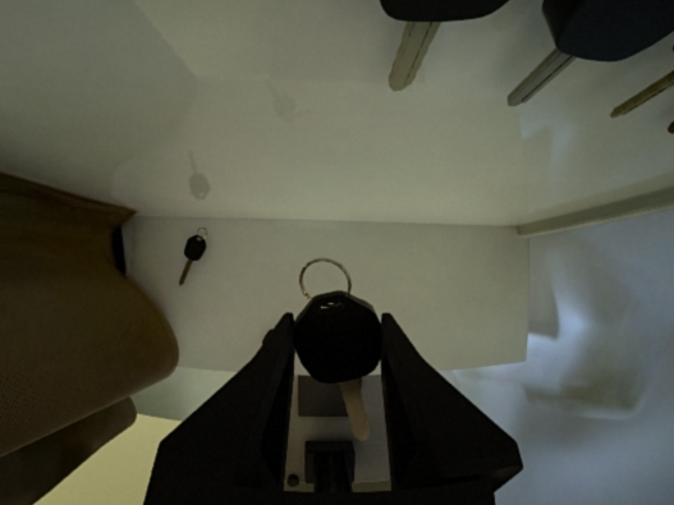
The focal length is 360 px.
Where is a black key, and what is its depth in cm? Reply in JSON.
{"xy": [348, 338], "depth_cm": 12.9}
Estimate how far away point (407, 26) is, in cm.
7.3
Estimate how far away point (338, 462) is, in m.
0.911
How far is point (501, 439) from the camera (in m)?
0.063
